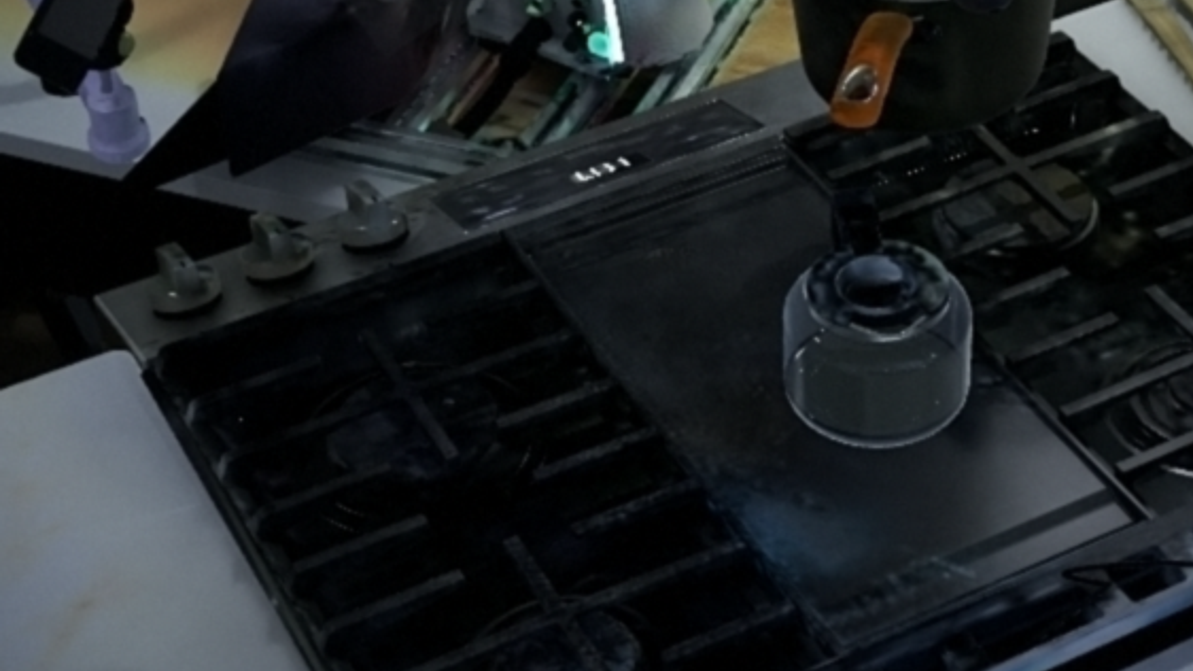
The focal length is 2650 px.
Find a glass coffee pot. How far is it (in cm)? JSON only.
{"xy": [894, 349], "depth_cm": 165.7}
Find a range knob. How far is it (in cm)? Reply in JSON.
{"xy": [274, 257], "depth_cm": 188.9}
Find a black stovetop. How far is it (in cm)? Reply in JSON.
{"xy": [1115, 134], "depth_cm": 195.6}
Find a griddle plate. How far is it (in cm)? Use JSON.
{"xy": [865, 551], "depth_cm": 163.4}
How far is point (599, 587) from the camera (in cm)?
168.2
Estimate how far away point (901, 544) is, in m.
1.637
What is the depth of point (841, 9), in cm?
169.8
